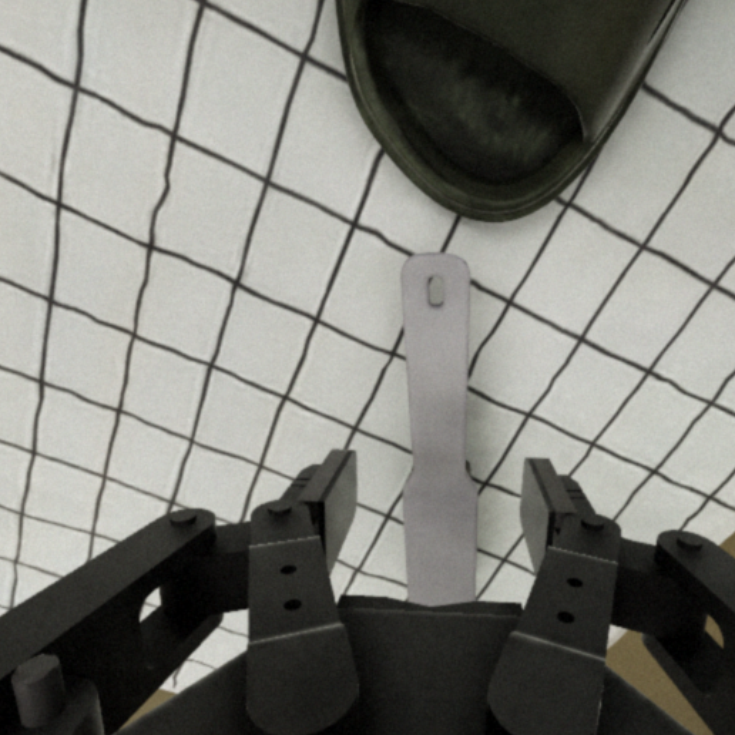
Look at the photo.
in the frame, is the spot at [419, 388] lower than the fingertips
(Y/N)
N.
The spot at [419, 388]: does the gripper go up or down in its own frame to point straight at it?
Up.
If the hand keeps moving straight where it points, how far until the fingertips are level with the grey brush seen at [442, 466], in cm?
7.3 centimetres.
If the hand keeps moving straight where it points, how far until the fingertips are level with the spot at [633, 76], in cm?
4.7 centimetres.
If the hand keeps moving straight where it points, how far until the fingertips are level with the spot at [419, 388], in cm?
5.8 centimetres.
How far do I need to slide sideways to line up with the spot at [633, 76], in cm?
Right by 6.2 centimetres.
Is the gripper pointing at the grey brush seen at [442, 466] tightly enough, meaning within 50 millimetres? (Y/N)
Y.
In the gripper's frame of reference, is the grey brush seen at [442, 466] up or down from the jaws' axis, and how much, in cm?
Down by 2.3 centimetres.
